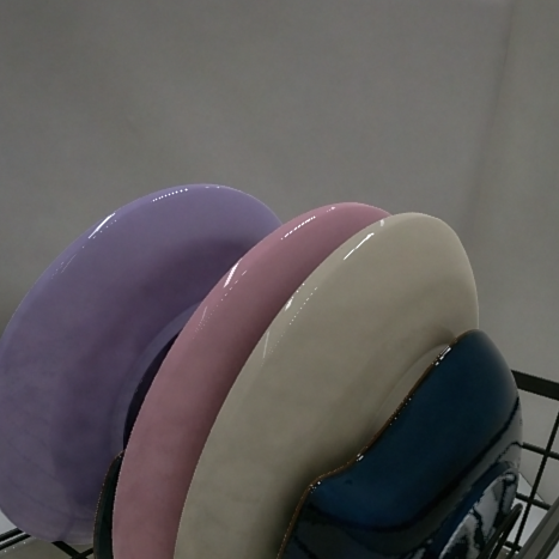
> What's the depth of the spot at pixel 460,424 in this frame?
Around 22.1cm
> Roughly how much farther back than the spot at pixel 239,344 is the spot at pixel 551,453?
Around 13.2cm
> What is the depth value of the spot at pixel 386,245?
Around 21.9cm
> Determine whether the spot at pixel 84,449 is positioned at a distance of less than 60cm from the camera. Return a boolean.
True
